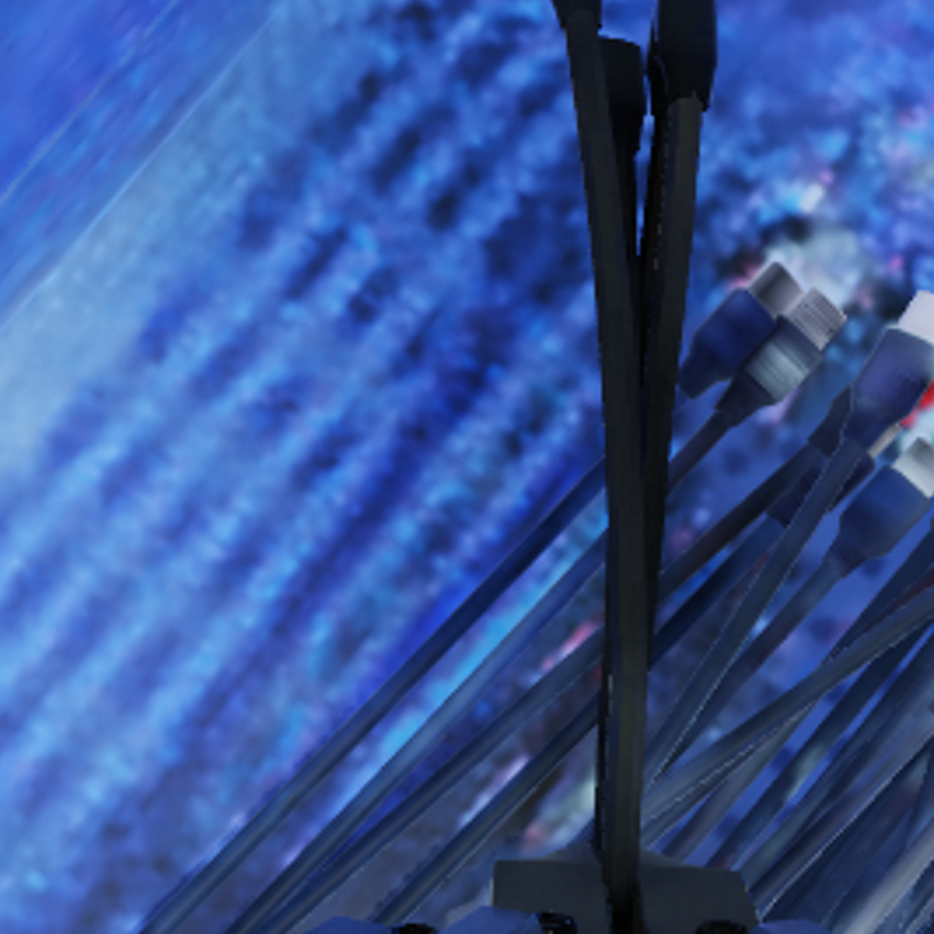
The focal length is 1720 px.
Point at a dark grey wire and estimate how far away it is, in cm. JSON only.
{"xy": [620, 634], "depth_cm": 18.9}
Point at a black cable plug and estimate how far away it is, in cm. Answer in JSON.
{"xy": [683, 15], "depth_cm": 21.6}
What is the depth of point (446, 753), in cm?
28.8
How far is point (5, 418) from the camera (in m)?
0.290
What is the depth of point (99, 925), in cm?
28.3
